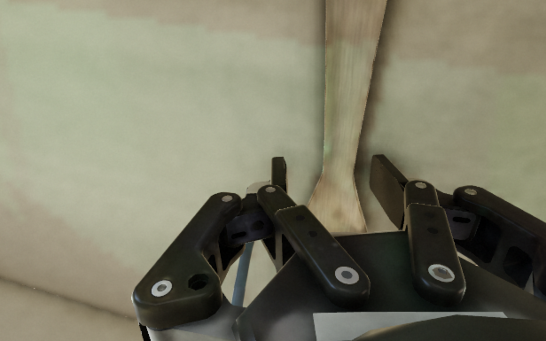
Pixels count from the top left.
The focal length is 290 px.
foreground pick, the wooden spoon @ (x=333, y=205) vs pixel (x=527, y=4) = pixel (x=527, y=4)
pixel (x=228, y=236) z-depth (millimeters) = 121
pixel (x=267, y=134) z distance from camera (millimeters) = 183
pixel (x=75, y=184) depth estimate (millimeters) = 261
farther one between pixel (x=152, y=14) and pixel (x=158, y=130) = pixel (x=158, y=130)
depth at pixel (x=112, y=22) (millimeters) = 168
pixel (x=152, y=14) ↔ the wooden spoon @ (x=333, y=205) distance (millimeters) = 156
